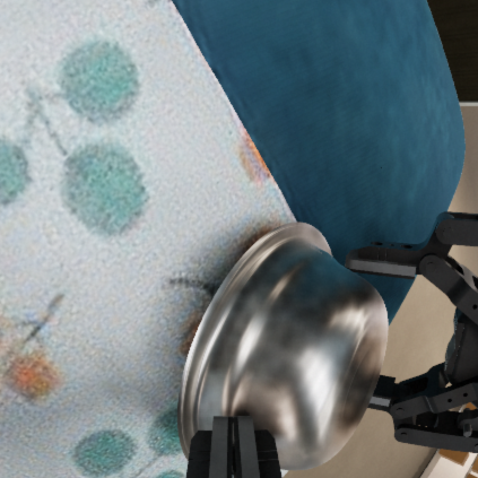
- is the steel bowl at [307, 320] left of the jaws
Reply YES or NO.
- NO
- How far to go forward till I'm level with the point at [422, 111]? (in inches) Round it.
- 7 in
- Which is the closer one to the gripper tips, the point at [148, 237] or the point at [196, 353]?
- the point at [196, 353]
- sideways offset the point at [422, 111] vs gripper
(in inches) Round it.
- 6 in right
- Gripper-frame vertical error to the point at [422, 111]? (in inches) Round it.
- 5 in up
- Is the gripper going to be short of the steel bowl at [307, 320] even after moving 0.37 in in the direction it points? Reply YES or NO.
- YES
